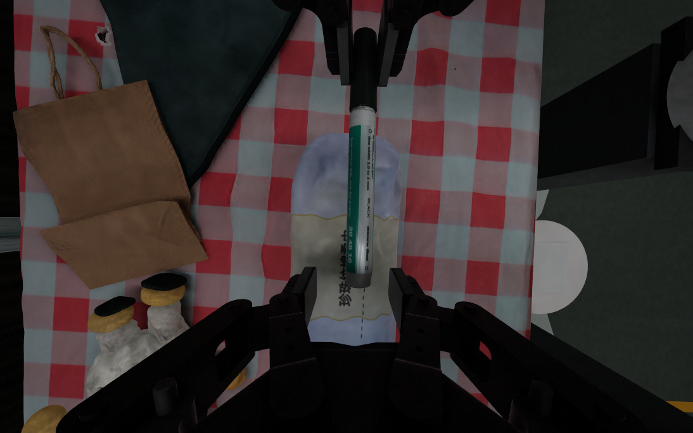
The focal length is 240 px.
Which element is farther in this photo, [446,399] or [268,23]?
[268,23]

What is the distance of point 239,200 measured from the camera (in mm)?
295

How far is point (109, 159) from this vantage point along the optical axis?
0.286m

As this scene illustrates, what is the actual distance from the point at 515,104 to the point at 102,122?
473mm

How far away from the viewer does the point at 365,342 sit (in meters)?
0.185

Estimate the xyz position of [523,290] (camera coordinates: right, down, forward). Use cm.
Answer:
(22.1, 9.3, 29.0)

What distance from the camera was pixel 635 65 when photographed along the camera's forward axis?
1.006 feet

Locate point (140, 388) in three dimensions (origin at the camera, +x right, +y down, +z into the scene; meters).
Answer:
(-0.053, 0.045, 0.065)

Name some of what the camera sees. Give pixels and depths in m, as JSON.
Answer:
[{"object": "marker pen", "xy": [360, 142], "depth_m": 0.136}, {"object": "brown paper bag", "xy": [129, 155], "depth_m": 0.285}]

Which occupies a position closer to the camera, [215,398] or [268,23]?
[215,398]

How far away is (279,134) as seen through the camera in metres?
0.296

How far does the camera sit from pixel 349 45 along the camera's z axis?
0.389 ft

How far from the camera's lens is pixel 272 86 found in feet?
0.973

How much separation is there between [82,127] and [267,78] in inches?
8.15

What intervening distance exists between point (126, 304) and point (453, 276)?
14.15 inches

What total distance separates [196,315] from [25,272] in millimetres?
207

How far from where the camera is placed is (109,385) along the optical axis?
66 millimetres

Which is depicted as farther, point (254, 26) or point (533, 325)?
point (533, 325)
